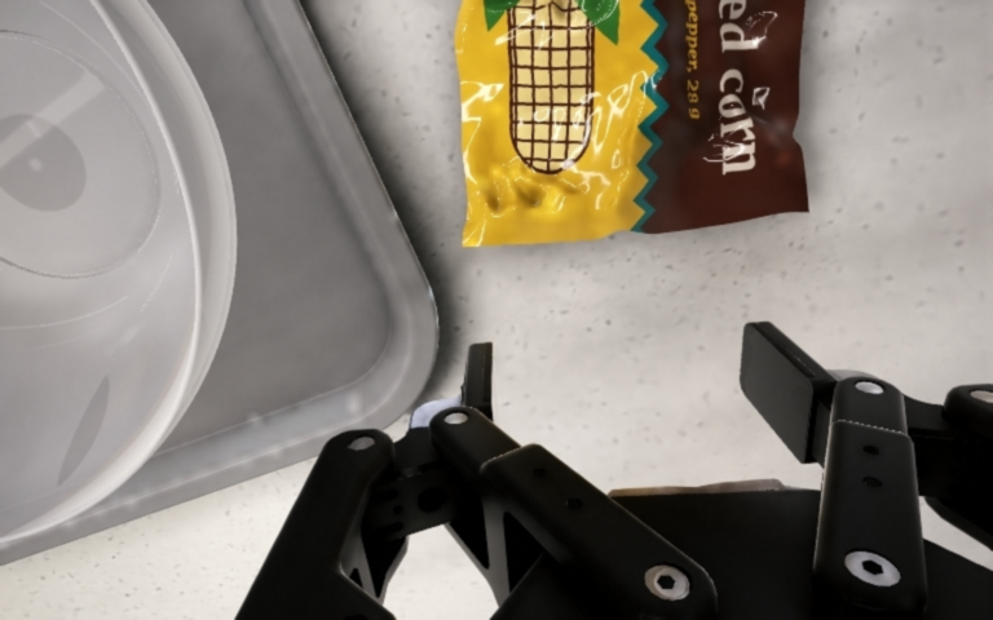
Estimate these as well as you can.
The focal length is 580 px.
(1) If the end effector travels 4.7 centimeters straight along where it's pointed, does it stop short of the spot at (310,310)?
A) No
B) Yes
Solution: B
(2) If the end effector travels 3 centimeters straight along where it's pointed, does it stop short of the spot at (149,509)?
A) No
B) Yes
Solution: B
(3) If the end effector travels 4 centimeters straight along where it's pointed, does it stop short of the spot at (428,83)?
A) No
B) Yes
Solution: B
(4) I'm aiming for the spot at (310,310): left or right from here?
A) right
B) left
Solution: B
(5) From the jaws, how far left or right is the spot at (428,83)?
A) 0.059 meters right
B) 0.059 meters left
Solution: B
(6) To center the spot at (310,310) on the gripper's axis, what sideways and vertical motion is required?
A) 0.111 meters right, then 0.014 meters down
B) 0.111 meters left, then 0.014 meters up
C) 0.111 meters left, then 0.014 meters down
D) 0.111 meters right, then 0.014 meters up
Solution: C
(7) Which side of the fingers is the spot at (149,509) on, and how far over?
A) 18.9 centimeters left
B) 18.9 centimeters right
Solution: A
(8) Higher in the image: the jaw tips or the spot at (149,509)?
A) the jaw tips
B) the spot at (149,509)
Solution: A
